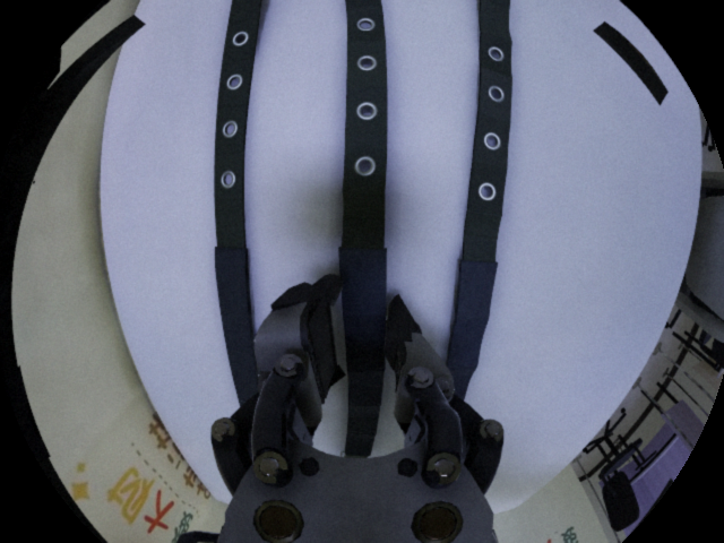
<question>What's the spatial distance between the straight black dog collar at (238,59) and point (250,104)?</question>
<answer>approximately 1.2 inches</answer>
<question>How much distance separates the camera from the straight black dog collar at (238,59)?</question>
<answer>approximately 3.7 inches</answer>
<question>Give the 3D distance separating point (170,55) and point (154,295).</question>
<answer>approximately 6.6 inches</answer>
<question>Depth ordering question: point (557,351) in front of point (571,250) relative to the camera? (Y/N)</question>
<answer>N</answer>
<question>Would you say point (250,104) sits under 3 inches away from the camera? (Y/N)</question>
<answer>N</answer>
